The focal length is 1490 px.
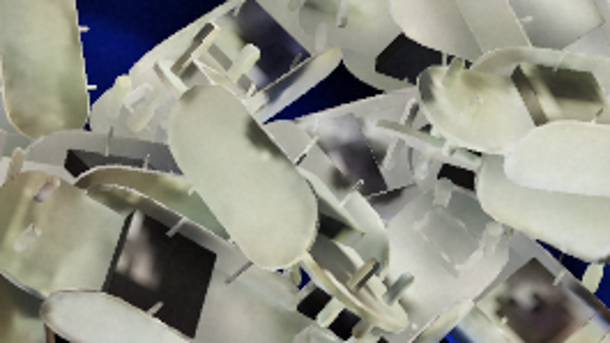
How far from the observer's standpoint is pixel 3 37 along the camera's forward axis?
0.371m

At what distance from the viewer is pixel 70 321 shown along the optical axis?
0.301 m

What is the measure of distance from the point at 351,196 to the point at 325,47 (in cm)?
8.8

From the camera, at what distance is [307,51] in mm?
407

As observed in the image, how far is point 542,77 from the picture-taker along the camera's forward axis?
1.188 ft

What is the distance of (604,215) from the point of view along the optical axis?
14.86 inches

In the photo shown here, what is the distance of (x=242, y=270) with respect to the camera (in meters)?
0.321

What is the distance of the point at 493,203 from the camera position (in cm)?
36.1

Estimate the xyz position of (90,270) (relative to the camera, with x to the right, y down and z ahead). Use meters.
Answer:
(-0.044, 0.021, 0.307)

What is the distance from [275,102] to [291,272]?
6.8cm

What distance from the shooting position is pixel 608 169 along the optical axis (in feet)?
1.162

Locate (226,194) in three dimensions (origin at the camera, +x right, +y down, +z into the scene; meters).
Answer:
(-0.017, 0.005, 0.325)

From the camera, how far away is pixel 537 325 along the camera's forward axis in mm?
382

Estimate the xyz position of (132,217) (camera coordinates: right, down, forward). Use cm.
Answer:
(-3.6, 1.0, 31.4)

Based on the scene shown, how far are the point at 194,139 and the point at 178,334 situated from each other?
0.172 ft
